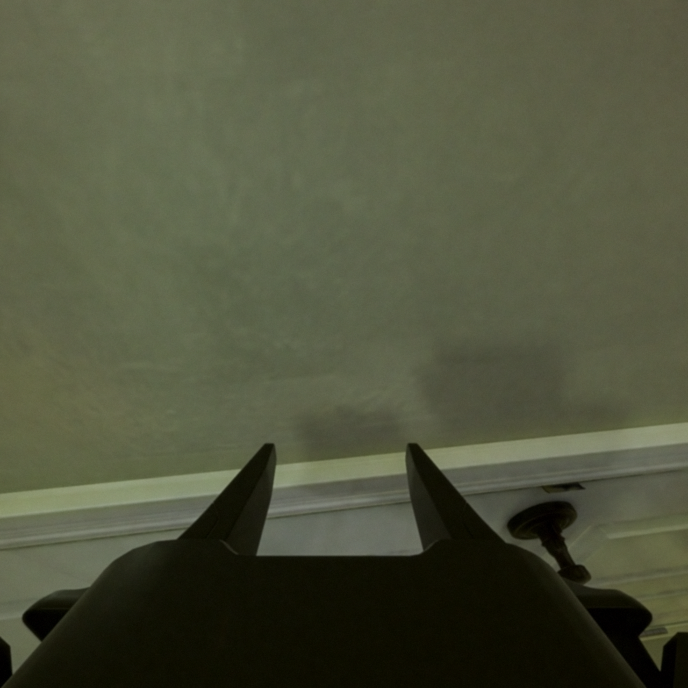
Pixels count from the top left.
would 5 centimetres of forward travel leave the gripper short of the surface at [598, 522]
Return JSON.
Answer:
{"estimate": true}
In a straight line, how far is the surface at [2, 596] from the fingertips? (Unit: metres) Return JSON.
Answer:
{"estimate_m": 0.392}
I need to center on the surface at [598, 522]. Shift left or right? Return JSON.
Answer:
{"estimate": "right"}
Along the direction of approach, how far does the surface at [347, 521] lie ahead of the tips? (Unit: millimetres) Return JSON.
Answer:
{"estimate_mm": 76}
